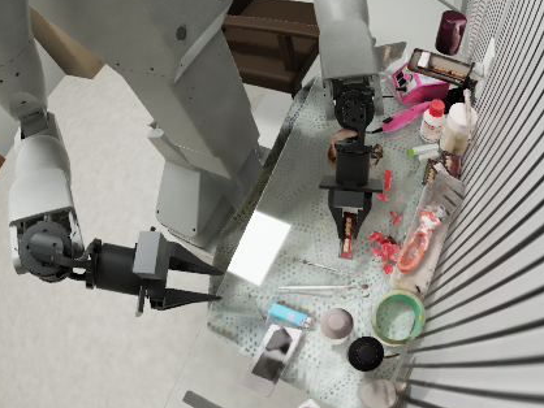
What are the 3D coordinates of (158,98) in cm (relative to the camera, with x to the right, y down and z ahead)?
(-23.6, -22.3, 69.2)

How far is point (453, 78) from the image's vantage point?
67.8 cm

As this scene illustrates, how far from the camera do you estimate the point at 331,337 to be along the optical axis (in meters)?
0.445

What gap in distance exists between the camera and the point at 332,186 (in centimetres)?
55.5

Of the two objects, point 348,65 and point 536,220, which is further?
point 348,65

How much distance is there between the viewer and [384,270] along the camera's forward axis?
0.597 m

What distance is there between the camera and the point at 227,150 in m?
0.879

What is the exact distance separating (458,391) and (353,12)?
58.1 cm

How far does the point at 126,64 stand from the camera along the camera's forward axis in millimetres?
614

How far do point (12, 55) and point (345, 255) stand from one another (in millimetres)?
635

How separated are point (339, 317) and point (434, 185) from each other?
30.7 cm

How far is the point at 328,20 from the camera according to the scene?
557mm

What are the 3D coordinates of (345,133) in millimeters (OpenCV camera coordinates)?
(140, -135, 657)

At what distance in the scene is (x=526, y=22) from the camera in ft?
1.154

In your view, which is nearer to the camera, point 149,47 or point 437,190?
point 149,47

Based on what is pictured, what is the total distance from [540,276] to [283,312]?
0.445 m

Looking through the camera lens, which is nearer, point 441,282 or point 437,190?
point 441,282

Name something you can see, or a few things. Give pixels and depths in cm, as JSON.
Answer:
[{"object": "tooth card", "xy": [348, 234], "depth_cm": 60.8}, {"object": "tub", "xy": [366, 391], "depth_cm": 45.7}]
